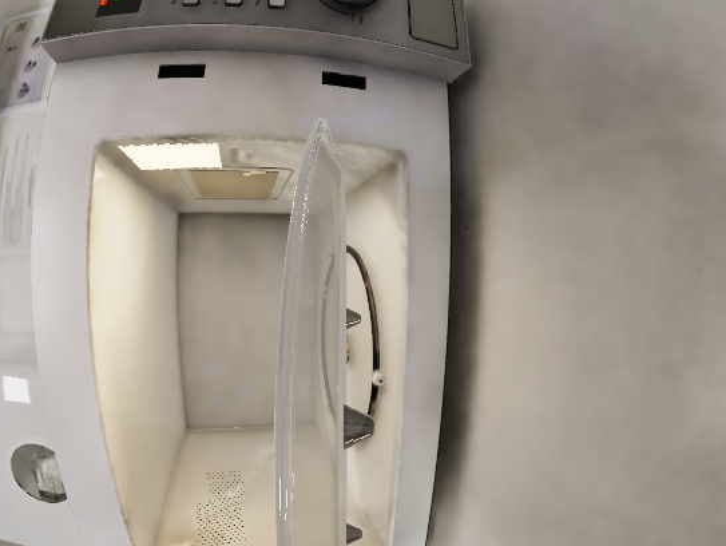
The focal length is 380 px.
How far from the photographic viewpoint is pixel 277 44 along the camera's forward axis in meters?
0.175

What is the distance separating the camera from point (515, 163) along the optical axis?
0.606ft

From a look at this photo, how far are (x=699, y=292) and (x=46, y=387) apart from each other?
291 mm

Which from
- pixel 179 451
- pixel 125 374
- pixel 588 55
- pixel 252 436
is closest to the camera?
pixel 588 55

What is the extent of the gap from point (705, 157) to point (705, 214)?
0.019 m

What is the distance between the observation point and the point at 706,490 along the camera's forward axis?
2.87 inches

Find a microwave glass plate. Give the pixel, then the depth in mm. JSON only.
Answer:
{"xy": [321, 383], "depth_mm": 63}

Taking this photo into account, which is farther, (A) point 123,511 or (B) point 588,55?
(A) point 123,511

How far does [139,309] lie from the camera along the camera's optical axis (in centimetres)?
25.3

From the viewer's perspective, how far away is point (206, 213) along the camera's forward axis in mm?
427

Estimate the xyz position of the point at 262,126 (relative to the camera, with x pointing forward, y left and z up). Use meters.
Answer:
(0.183, 0.051, 0.077)

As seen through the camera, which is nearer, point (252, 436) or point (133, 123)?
point (133, 123)

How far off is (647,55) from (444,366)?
0.194 meters

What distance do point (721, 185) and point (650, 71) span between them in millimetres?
52

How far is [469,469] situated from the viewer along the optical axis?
0.689ft

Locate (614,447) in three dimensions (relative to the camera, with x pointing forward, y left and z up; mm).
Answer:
(116, -101, -66)

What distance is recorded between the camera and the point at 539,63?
0.523 feet

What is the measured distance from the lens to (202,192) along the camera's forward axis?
30.7 cm

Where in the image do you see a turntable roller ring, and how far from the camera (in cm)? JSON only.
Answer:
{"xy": [377, 378], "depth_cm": 24.3}
